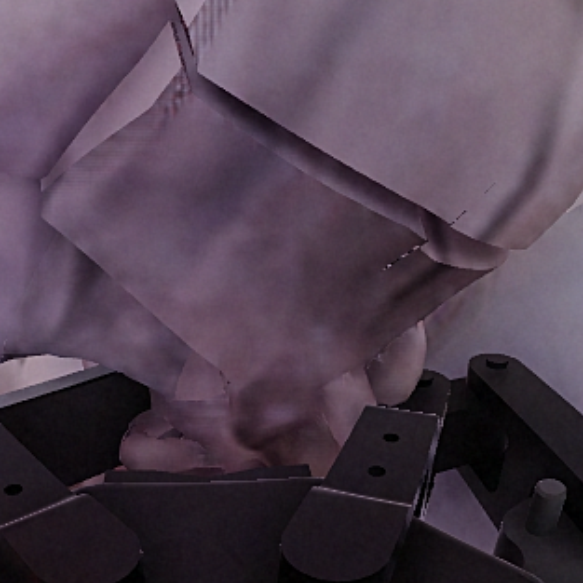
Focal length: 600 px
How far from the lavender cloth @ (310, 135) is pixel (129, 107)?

~2.2 centimeters

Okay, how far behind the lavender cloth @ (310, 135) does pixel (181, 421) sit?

Around 6.2 centimeters, I think.

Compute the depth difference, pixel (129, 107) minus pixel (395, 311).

About -2.6 centimeters.

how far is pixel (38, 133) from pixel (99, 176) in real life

Approximately 1.2 centimeters.

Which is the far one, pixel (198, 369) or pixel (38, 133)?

Pixel (198, 369) is the more distant one.

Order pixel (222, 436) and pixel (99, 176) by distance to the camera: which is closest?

I'd say pixel (99, 176).

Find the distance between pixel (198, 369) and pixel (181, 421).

I'd say 1.3 centimeters.

